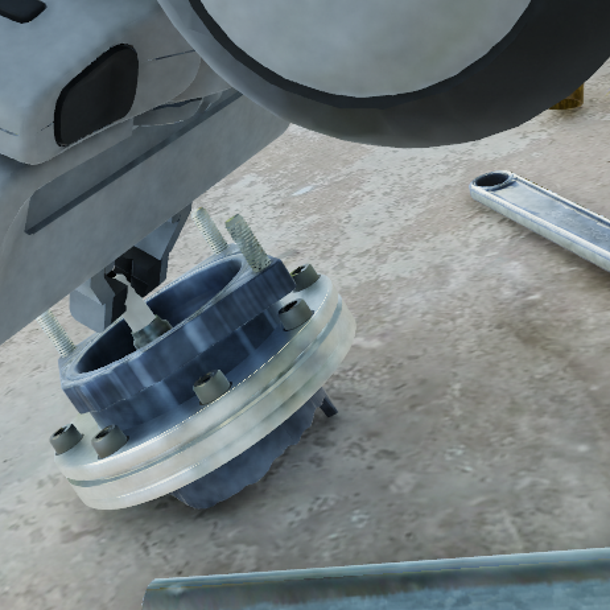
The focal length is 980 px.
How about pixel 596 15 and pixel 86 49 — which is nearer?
pixel 596 15

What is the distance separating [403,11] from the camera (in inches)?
6.14

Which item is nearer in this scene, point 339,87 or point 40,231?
point 339,87

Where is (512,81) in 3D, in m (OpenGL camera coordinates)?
(0.036, 0.039, -0.170)

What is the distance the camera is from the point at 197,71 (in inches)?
11.37

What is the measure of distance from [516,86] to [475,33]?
1.8cm

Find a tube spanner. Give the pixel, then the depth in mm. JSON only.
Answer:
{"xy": [483, 598], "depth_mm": 281}

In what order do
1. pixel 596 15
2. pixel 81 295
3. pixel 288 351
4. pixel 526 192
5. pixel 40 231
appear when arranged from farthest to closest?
pixel 526 192 > pixel 81 295 > pixel 288 351 > pixel 40 231 > pixel 596 15

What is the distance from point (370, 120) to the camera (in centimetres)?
17.9

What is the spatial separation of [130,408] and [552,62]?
9.25 inches

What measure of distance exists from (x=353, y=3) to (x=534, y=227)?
1.195ft

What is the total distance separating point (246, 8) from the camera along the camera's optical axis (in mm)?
164

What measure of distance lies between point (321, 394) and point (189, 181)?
0.333 feet

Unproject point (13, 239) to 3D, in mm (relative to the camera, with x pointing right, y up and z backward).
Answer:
(-86, 19, -286)

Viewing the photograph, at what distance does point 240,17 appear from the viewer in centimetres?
16.6

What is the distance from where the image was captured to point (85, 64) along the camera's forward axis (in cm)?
25.3

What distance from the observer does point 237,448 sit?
1.122 ft

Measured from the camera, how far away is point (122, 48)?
10.27 inches
